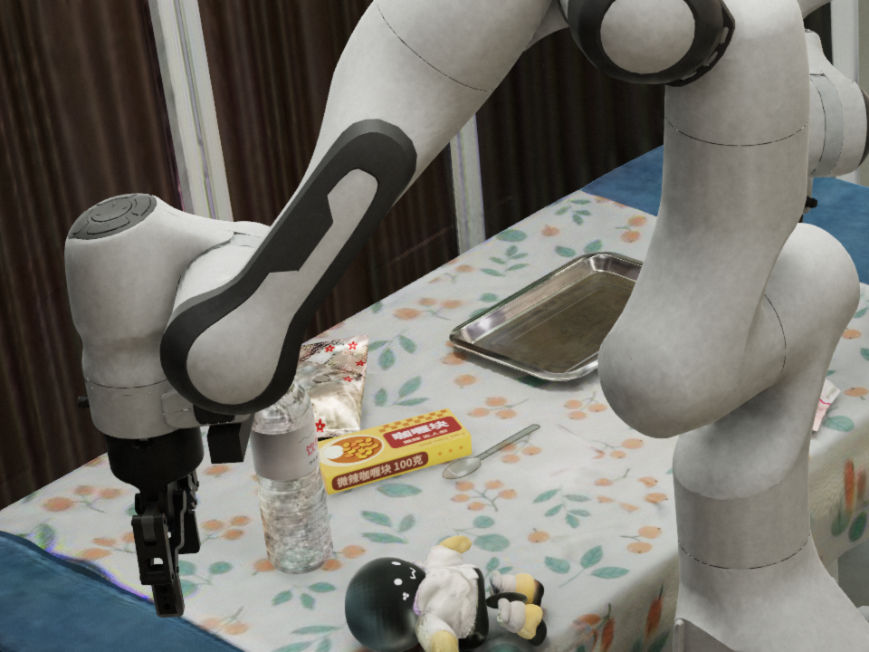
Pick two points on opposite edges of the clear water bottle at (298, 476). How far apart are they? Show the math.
Real span ≈ 5.9 cm
Opposite edges: (257, 483), (321, 473)
Span in pixels = sqrt((321 - 257)^2 + (483 - 473)^2) = 65 px
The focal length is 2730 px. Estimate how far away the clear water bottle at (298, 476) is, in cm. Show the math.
Depth = focal length * real span / span in pixels = 2730 * 5.9 / 65 = 247.8 cm
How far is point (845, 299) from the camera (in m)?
2.188
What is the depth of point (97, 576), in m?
2.555
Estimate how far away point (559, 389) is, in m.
2.793
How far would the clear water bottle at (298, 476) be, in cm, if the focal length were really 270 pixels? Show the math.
Depth = focal length * real span / span in pixels = 270 * 5.9 / 65 = 24.5 cm
